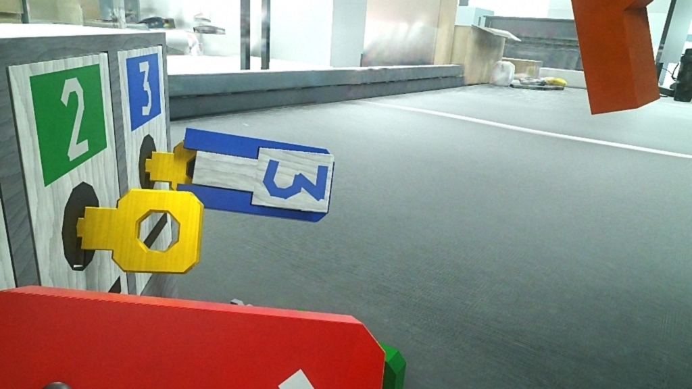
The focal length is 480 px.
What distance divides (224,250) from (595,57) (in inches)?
12.82

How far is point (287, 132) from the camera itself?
0.890m

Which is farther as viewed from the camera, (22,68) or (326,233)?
(326,233)

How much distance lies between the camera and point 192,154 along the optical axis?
0.215 m

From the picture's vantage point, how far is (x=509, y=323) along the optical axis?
0.335m

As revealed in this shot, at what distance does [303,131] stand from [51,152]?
0.793m

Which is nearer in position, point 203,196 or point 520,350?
point 203,196

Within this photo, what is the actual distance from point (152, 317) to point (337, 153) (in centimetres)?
68.6

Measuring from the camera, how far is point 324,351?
0.089 meters

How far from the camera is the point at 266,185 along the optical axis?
0.703ft

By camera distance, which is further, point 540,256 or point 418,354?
point 540,256

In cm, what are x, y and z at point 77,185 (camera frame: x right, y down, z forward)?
(-8.0, -0.3, 14.3)

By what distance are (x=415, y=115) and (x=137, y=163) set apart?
1047 mm

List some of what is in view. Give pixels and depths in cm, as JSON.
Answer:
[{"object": "long grey bar", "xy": [203, 111], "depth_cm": 95.8}, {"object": "key", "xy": [128, 217], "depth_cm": 14.9}, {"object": "open carton", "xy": [470, 54], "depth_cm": 197.4}, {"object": "blue rectangular block", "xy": [251, 179], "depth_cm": 21.5}]

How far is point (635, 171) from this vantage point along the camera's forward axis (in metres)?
0.794

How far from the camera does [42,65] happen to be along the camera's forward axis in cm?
12.1

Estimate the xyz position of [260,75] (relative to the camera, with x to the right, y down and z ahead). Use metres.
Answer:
(-0.188, -0.261, 1.057)

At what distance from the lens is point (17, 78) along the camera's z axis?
11.0cm
